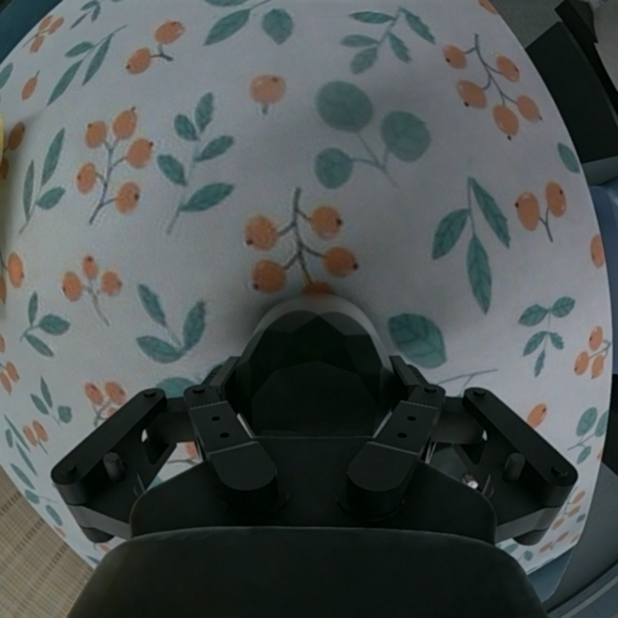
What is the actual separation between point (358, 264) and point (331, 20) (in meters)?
0.16

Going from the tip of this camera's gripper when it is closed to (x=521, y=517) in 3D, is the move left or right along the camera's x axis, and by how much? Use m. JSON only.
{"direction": "right", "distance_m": 0.047}

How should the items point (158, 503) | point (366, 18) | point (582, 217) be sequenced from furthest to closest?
point (582, 217), point (366, 18), point (158, 503)

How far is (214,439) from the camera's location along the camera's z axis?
69 mm

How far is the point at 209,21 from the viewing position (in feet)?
0.43

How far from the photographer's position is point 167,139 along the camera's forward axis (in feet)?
0.49

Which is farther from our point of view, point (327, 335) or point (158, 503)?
point (327, 335)

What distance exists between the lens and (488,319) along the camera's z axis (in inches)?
6.66

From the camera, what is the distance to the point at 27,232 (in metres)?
0.16

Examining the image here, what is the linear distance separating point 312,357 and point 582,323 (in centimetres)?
22.0

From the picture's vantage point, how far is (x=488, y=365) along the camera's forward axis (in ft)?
0.58

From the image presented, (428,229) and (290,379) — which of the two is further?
(428,229)

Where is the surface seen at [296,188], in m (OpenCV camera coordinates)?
(-0.007, -0.066, 0.157)

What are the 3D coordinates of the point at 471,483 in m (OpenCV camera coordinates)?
(0.124, 0.133, 0.181)

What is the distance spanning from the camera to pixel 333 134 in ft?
0.49

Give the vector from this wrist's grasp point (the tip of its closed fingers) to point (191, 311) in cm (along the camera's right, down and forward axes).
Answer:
(-7.4, -3.2, 2.1)

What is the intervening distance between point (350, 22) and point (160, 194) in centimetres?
16.5

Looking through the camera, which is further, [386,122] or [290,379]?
[386,122]

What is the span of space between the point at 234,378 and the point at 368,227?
10.5 cm

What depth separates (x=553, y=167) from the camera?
14.4 cm

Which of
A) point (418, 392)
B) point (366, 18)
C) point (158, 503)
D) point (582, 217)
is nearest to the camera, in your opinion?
point (158, 503)

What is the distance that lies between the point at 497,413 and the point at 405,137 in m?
0.15

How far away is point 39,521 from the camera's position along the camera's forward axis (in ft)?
0.99

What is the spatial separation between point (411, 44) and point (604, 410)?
1.156 ft

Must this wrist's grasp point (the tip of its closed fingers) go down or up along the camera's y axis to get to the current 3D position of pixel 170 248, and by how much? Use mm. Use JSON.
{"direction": "up", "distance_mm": 69}

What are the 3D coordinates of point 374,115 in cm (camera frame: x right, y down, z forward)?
(3.7, -11.1, 14.6)

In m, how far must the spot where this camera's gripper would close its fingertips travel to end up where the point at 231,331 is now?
0.06
